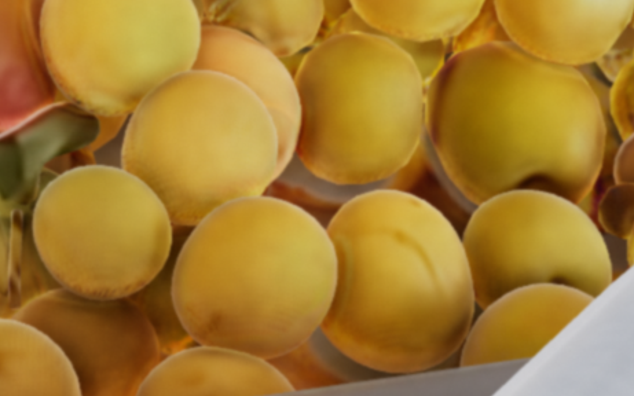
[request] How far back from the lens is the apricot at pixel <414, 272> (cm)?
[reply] 33.3cm.
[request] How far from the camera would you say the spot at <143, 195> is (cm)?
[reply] 32.0cm.
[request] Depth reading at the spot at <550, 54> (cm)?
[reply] 36.9cm.
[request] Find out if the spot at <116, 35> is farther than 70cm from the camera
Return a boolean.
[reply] False
